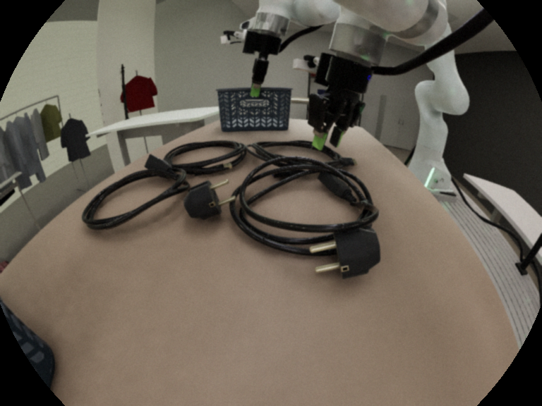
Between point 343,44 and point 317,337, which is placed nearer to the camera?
point 317,337

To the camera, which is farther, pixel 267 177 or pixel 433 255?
pixel 267 177

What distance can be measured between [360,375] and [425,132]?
72.1 cm

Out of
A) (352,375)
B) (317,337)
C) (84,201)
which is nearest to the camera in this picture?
(352,375)

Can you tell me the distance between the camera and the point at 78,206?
0.213 meters

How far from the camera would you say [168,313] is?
4.33 inches

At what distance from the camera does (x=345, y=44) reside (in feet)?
0.693

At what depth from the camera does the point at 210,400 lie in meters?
0.065

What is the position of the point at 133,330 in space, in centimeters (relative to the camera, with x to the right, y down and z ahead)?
(-9.3, 8.6, 9.3)

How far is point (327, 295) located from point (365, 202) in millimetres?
112

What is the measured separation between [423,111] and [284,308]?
2.482 ft

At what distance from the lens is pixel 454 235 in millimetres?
172

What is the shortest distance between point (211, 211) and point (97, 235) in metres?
0.150

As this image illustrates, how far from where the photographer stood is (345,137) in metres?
0.531

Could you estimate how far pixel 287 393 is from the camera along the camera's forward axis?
0.234ft

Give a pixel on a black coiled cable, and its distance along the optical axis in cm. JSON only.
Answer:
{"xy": [197, 166], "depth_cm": 28.3}

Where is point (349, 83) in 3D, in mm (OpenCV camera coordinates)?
(121, -184, 252)

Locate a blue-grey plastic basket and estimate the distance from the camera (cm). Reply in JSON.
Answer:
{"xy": [248, 120], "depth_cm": 53.2}

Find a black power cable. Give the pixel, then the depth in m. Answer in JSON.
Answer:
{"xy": [198, 203], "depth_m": 0.174}

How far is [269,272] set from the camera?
14.7cm
